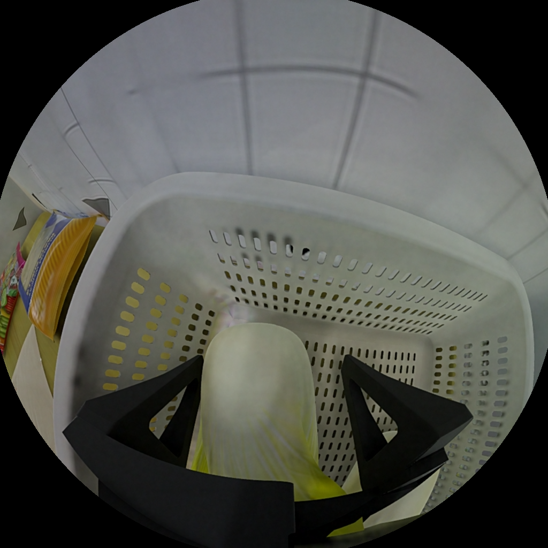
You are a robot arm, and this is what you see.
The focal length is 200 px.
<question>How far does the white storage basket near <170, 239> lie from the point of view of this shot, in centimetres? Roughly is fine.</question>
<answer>roughly 9cm</answer>
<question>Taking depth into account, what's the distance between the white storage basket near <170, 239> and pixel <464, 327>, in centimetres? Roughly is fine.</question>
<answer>roughly 22cm</answer>
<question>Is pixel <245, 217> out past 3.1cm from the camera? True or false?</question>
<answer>true</answer>
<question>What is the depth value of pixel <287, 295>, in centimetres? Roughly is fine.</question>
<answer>roughly 12cm</answer>
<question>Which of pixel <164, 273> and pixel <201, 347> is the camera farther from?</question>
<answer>pixel <201, 347></answer>
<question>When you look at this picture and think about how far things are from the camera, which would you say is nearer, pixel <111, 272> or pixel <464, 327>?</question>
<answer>pixel <111, 272></answer>
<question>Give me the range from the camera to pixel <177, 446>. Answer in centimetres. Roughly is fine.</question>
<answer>roughly 6cm</answer>
